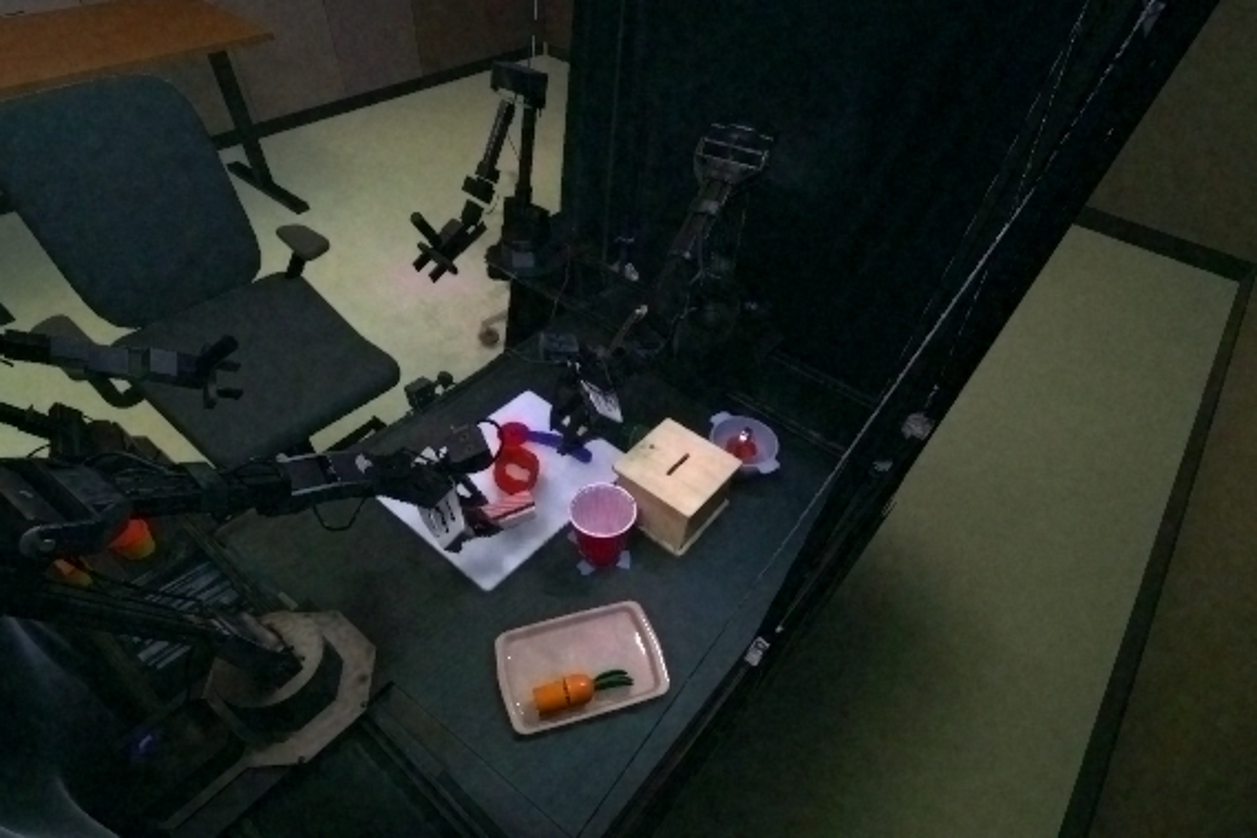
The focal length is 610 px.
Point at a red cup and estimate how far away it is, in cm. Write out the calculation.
Pixel: (590, 505)
Edges: (600, 484), (600, 567)
Size in the image = 567 - 484 = 83 px
Actual size ≈ 12.9 cm
Distance = focal length · actual size / size in the image = 610 · 12.9 / 83 = 94.8 cm
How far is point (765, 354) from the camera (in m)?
1.272
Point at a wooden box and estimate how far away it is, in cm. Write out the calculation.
Pixel: (663, 489)
Edges: (638, 531), (703, 438)
Size in the image = √((703 - 638)² + (531 - 438)²) = 113 px
Actual size ≈ 18.5 cm
Distance = focal length · actual size / size in the image = 610 · 18.5 / 113 = 99.9 cm
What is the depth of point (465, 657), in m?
0.858
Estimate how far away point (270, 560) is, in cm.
93.7
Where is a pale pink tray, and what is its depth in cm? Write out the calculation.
Pixel: (551, 648)
Edges: (499, 687), (660, 643)
Size in the image = √((660 - 499)² + (687 - 643)²) = 167 px
Actual size ≈ 23.2 cm
Distance = focal length · actual size / size in the image = 610 · 23.2 / 167 = 84.7 cm
